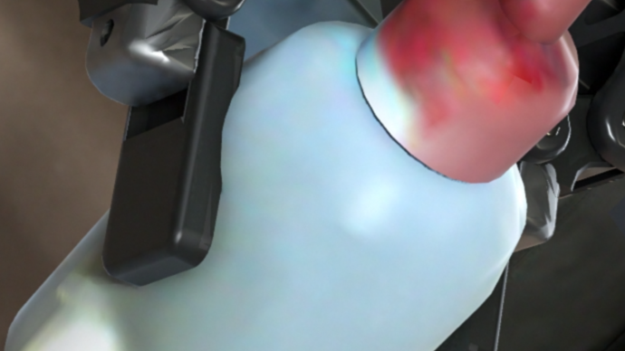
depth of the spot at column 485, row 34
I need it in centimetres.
55.9cm
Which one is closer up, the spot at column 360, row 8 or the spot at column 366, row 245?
the spot at column 366, row 245
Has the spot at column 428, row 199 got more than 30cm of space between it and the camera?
yes
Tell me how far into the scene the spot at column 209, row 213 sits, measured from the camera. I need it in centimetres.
57.0cm
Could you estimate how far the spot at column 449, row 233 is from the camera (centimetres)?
57.0cm
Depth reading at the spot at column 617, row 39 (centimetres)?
64.0cm
